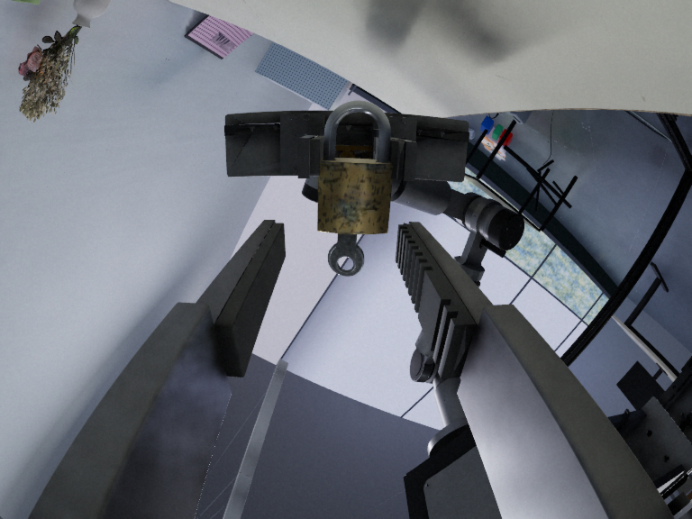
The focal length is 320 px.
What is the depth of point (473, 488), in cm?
29.8
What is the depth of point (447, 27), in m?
0.192
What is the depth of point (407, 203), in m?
0.447
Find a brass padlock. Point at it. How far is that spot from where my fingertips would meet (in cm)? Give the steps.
Where the fingertips would meet: at (341, 240), depth: about 9.8 cm
Brass padlock: at (350, 204), depth: about 9.9 cm
Ahead = object depth - fingertip depth = 9.9 - 9.8 = 0.1 cm
Right of the fingertips: about 0.3 cm
Down from the fingertips: about -1.1 cm
Straight-line distance = sqrt(ahead^2 + right^2 + down^2) = sqrt(0.1^2 + 0.3^2 + (-1.1)^2) = 1.1 cm
